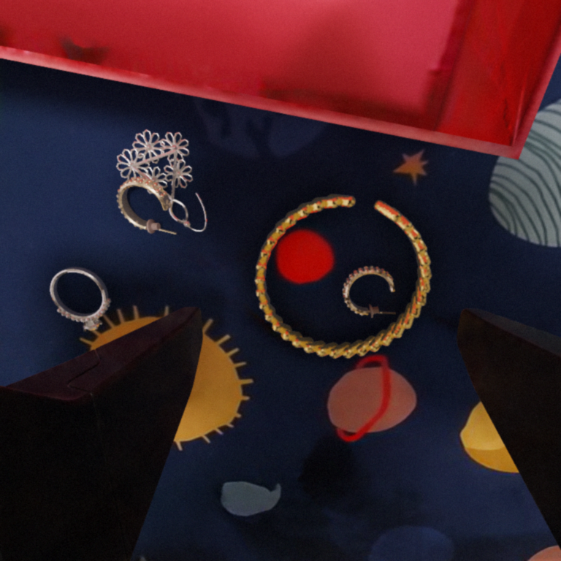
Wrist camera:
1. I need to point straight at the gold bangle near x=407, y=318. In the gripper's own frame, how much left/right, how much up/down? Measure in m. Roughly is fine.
0.03 m to the right, then 0.01 m down
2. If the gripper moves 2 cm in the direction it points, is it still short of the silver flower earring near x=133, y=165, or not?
yep
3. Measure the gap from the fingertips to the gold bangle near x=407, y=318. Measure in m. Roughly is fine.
0.04 m
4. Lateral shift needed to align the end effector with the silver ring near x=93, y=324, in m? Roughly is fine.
0.08 m to the left
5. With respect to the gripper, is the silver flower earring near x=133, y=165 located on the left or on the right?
left
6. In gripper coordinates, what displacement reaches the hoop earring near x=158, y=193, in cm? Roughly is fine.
5 cm to the left, then 3 cm up, then 3 cm forward
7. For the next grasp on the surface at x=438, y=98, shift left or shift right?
right
